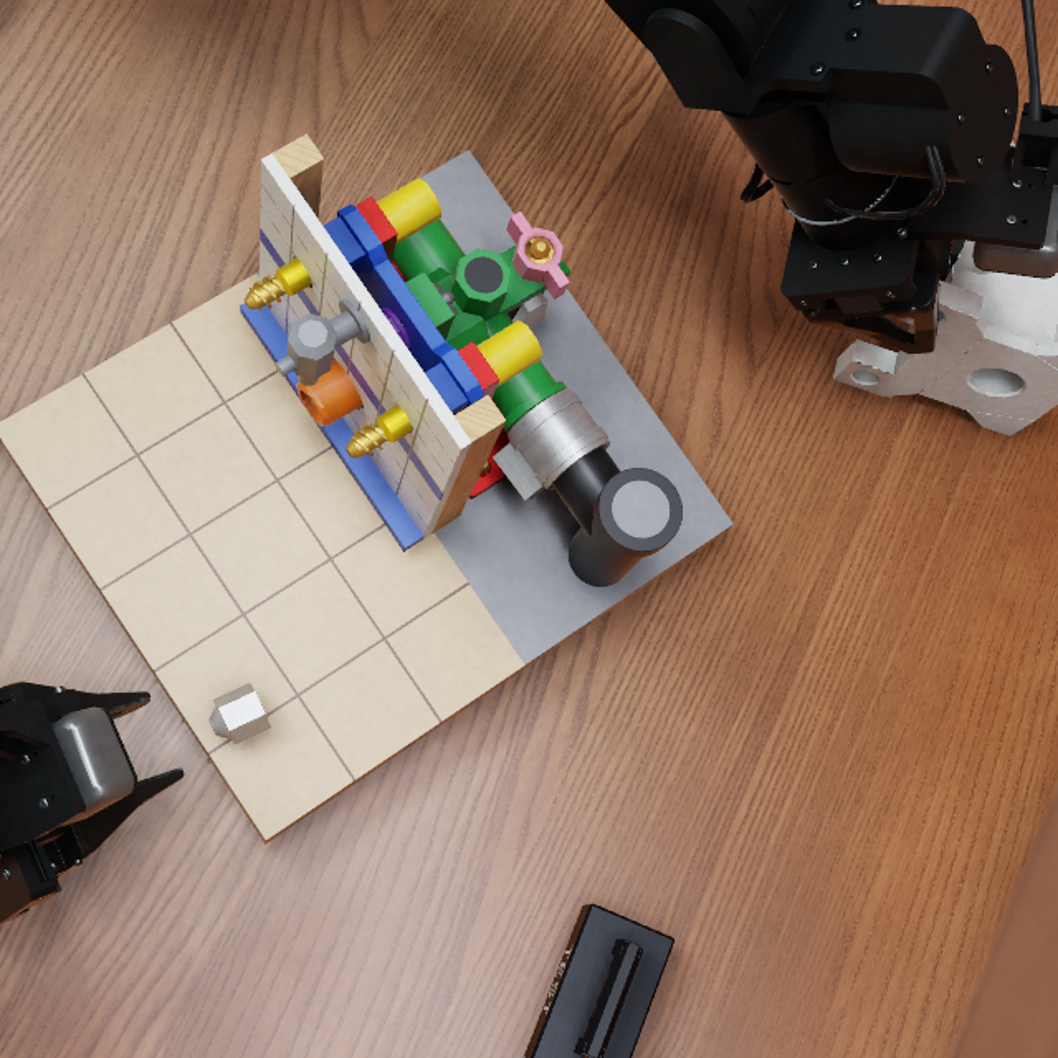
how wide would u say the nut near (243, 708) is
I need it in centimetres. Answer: 2.7cm
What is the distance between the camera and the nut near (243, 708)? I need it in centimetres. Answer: 88.3cm
